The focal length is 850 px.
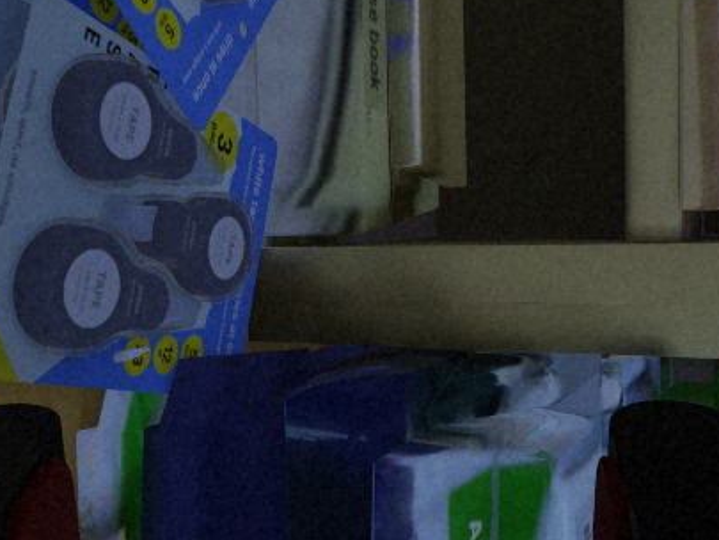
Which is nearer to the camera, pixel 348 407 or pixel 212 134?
pixel 348 407

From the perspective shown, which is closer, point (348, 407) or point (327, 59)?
point (348, 407)

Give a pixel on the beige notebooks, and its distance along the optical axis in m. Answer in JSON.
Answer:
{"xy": [418, 27], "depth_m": 0.448}

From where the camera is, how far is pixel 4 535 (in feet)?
0.450

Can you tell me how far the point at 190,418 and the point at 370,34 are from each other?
20.7cm

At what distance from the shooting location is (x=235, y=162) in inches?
15.45

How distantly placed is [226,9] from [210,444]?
193 millimetres

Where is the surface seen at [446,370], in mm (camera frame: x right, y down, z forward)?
(39, 45, 381)

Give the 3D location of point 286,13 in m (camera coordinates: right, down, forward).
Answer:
(-0.037, -0.131, 0.436)

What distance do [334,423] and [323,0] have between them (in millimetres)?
212

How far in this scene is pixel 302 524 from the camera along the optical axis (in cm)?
36.7

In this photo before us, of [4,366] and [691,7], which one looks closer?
[4,366]

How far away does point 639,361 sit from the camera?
42.3 cm

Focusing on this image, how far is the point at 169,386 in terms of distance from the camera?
362mm

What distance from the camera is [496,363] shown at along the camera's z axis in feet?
1.265

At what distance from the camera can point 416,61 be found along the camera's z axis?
17.66 inches

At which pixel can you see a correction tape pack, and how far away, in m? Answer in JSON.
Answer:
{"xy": [116, 224], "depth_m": 0.313}

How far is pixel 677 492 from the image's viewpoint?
13.5 centimetres

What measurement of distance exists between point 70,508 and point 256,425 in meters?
0.227
